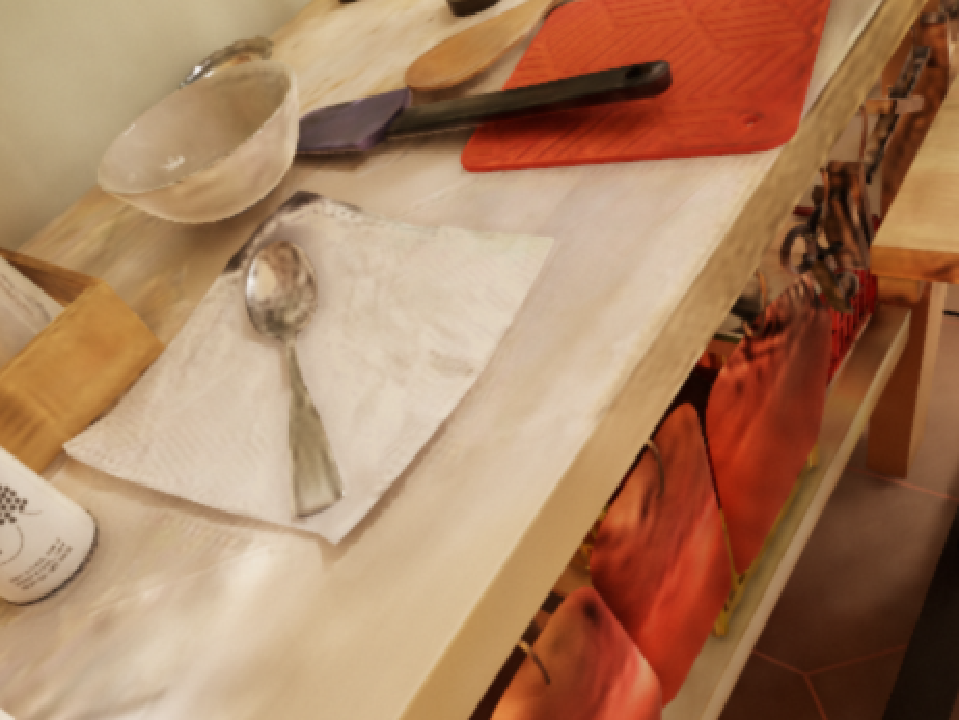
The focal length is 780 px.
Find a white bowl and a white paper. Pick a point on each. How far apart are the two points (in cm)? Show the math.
White bowl: at (250, 127), depth ~ 55.4 cm
White paper: at (380, 382), depth ~ 36.0 cm
Offset in the image plane ~ 23.5 cm
Depth offset = 55.4 - 36.0 = 19.4 cm
Distance = sqrt(offset in the image plane**2 + depth offset**2) = sqrt(23.5**2 + 19.4**2) = 30.5 cm
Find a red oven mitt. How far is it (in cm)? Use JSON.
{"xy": [773, 374], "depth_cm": 55.9}
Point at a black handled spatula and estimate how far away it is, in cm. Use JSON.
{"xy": [347, 117], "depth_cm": 53.7}
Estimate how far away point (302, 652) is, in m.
0.29
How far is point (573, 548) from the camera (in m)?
0.32
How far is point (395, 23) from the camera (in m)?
0.64
